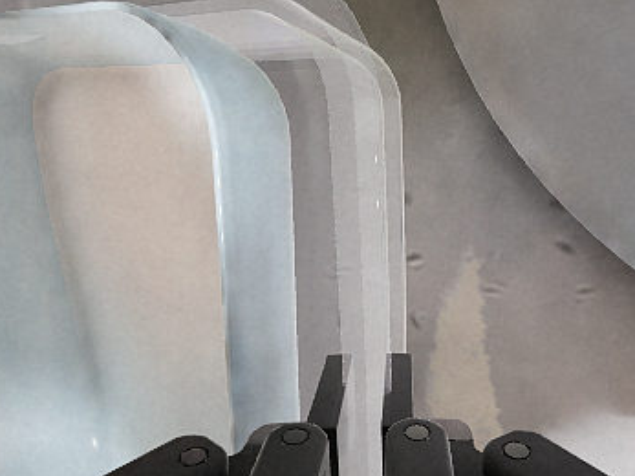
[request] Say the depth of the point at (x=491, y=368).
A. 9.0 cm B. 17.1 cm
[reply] B.
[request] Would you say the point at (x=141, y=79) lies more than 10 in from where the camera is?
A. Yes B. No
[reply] B.
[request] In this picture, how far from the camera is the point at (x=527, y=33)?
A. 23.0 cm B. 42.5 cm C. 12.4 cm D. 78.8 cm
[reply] C.
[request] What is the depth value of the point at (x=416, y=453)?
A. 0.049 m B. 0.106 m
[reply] B.
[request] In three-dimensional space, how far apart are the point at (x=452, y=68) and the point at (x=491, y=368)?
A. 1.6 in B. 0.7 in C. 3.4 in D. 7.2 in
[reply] C.
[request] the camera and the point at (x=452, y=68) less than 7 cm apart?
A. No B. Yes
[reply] A.
